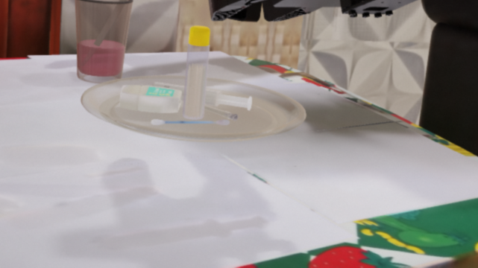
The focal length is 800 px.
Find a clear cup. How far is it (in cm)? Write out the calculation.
Pixel: (101, 55)
Endpoints: (76, 38), (126, 38)
Size in the image = 126 - 76 = 50 px
Real size ≈ 5.8 cm
Depth = focal length × real size / size in the image = 800 × 5.8 / 50 = 92.8 cm
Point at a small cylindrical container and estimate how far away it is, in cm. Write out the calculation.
Pixel: (194, 56)
Endpoints: (192, 119), (198, 46)
Size in the image = √((198 - 192)² + (119 - 46)²) = 73 px
Real size ≈ 7.7 cm
Depth = focal length × real size / size in the image = 800 × 7.7 / 73 = 84.4 cm
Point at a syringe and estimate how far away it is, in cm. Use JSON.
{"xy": [218, 97], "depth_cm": 87.9}
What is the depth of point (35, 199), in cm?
60.4
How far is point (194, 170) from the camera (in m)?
0.699
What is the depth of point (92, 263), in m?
0.513
